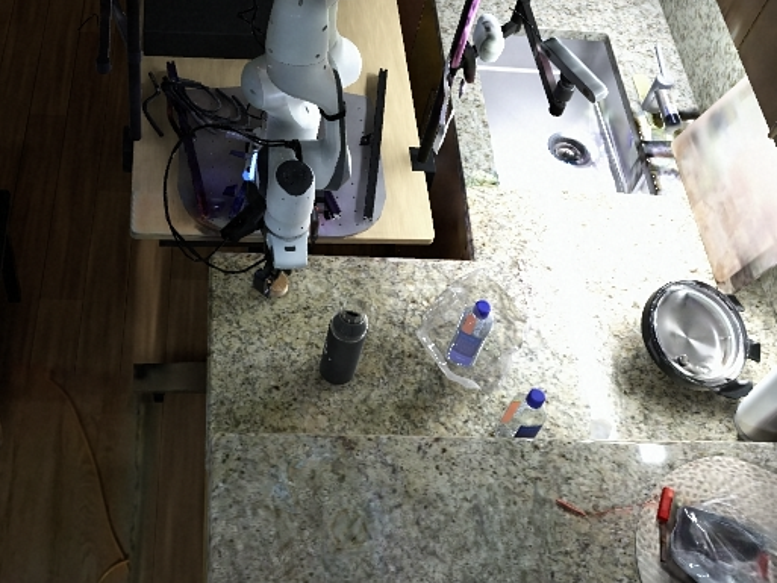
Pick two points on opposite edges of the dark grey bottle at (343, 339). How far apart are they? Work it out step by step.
Physical span ≈ 6.9 cm
Opposite edges: (327, 335), (363, 346)
Span in pixels = √((363 - 327)² + (346 - 335)²) = 38 px
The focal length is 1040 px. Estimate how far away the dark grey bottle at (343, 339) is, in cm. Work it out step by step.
Depth = focal length × physical span / span in pixels = 1040 × 6.9 / 38 = 188.8 cm
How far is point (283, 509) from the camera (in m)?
1.739
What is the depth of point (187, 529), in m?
2.762
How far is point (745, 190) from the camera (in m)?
2.269
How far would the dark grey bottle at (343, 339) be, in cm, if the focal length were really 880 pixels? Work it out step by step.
Depth = focal length × physical span / span in pixels = 880 × 6.9 / 38 = 159.8 cm
